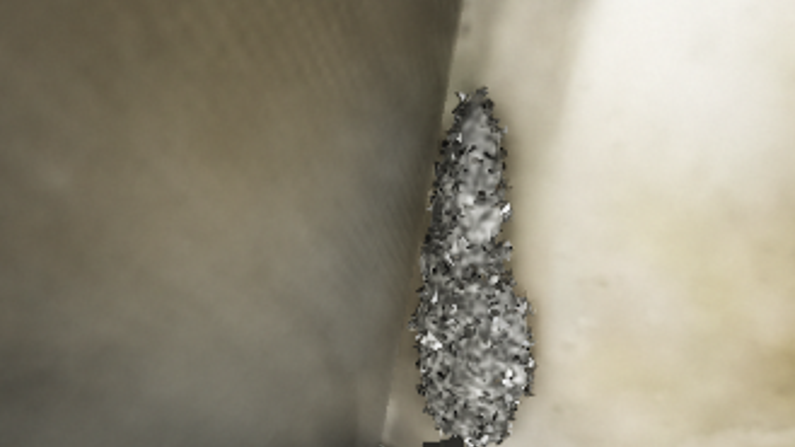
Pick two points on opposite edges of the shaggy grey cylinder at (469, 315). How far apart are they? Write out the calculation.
Physical size ≈ 13.7 cm
Opposite edges: (442, 140), (490, 442)
Size in pixels = √((490 - 442)² + (442 - 140)²) = 306 px
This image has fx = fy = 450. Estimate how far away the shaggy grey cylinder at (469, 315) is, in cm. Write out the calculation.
Depth = focal length × physical size / size in pixels = 450 × 13.7 / 306 = 20.1 cm
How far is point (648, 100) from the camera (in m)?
0.158
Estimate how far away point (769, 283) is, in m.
0.163
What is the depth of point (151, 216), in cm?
8.3
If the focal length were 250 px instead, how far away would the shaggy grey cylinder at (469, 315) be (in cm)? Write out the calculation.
Depth = focal length × physical size / size in pixels = 250 × 13.7 / 306 = 11.2 cm
